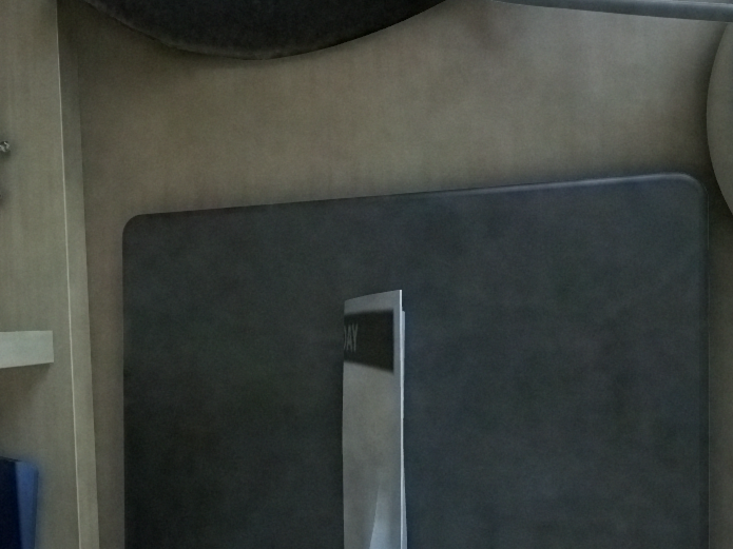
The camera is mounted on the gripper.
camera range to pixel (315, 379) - 24 cm
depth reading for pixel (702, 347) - 20 cm
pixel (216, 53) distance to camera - 28 cm
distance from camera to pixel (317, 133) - 26 cm
